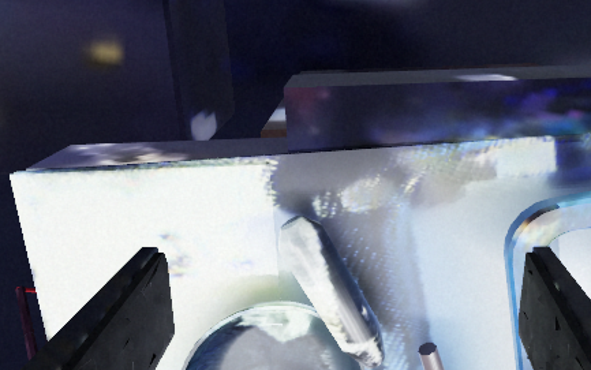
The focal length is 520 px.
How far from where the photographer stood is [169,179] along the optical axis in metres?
0.262

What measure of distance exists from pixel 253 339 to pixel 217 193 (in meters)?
0.083

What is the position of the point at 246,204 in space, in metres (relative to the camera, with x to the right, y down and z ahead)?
(-0.023, 0.009, 0.263)

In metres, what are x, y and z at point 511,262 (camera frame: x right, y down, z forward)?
(0.089, 0.032, 0.208)

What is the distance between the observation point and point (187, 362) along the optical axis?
0.890 ft

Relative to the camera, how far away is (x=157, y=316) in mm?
132

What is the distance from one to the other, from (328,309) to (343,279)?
0.051ft

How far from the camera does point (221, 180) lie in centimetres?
26.0

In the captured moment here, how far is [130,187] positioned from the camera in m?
0.266

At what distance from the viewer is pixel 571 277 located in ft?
0.356

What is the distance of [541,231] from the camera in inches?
7.91

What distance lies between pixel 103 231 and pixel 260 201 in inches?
3.10

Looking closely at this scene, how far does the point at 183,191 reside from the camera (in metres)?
0.264

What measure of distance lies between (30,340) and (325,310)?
0.749 ft

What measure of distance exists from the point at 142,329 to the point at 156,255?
0.018 metres

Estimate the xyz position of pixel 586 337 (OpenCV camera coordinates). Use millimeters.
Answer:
(54, 28, 92)

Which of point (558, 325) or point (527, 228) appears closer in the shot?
point (558, 325)

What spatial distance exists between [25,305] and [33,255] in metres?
0.149

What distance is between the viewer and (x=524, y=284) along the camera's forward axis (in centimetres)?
12.3
